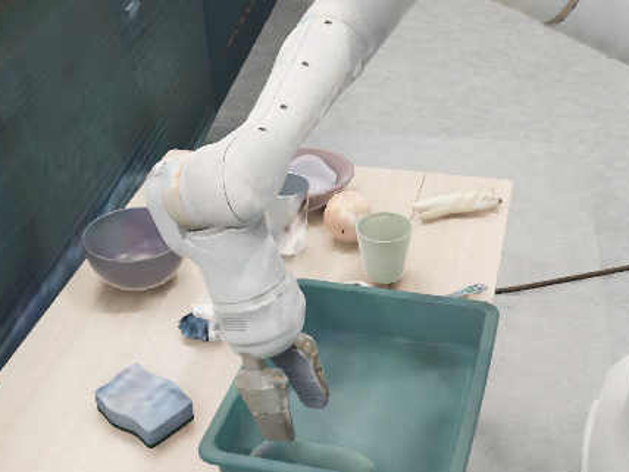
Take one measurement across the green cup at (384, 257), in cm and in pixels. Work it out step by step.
Real size: about 10.3 cm
Edge pixels: (384, 211), (384, 283)
Apparent size = 283 - 211 = 72 px
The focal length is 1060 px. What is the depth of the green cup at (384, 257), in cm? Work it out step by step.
Distance from the camera = focal length * real size / apparent size = 1060 * 10.3 / 72 = 151.6 cm
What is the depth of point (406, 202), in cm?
166.5
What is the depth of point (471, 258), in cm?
153.3
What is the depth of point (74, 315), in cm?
141.6
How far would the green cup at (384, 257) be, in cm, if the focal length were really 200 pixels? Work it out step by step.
Distance from the camera = focal length * real size / apparent size = 200 * 10.3 / 72 = 28.6 cm
